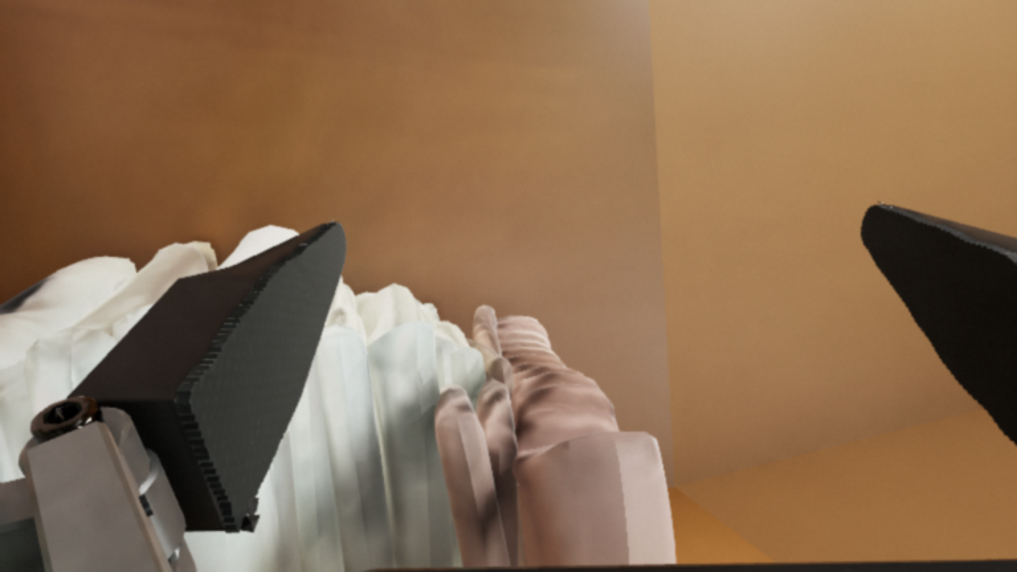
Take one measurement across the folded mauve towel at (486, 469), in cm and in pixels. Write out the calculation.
Actual size ≈ 3.3 cm
Edge pixels: (443, 476), (512, 466)
Size in pixels = sqrt((512 - 443)^2 + (476 - 466)^2) = 70 px
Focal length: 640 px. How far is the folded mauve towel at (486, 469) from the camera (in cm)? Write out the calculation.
Distance = focal length * actual size / size in pixels = 640 * 3.3 / 70 = 30.2 cm
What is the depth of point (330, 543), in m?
0.339
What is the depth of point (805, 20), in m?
0.728
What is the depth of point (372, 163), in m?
0.597
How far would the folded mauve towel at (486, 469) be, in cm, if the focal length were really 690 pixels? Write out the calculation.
Distance = focal length * actual size / size in pixels = 690 * 3.3 / 70 = 32.5 cm
